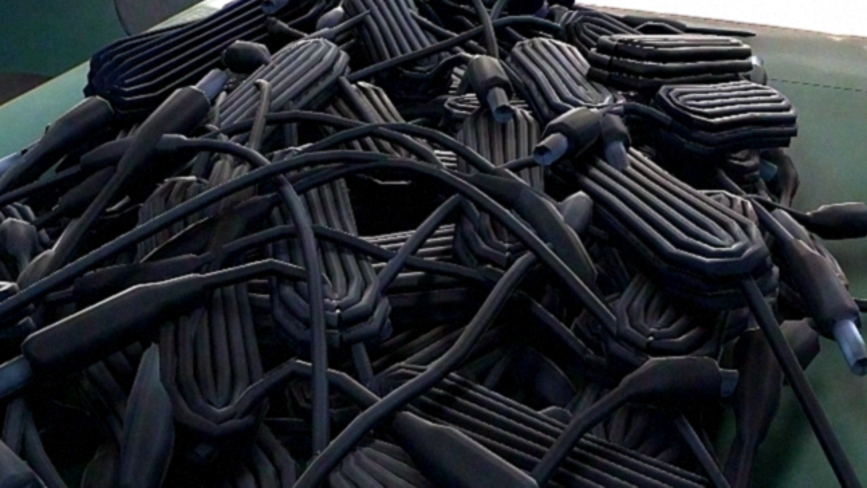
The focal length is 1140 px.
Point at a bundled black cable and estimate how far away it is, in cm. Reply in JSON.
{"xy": [205, 428], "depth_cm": 21.0}
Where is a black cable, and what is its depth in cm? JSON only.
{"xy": [497, 89], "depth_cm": 31.0}
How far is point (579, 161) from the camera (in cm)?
30.0
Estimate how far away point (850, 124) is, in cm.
43.5
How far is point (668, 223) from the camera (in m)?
0.249
